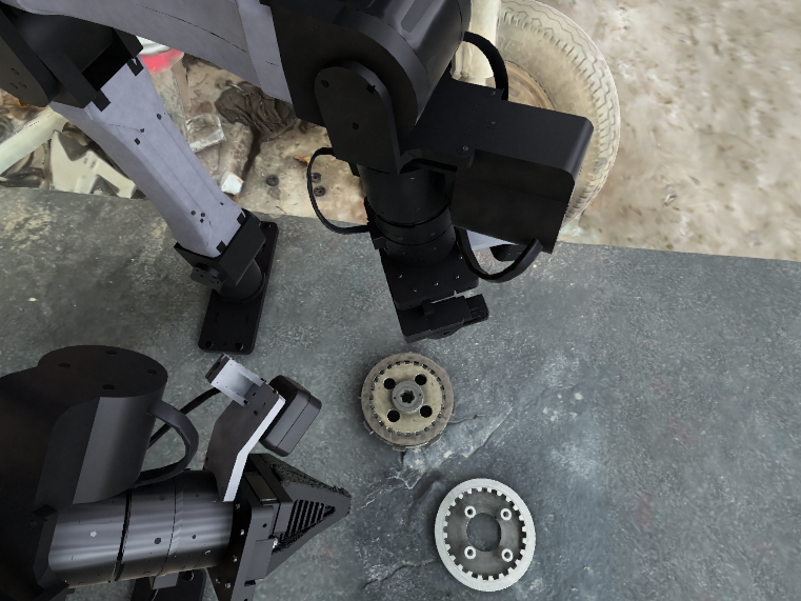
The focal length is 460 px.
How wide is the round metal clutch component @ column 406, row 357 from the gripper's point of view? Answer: 10.9 cm
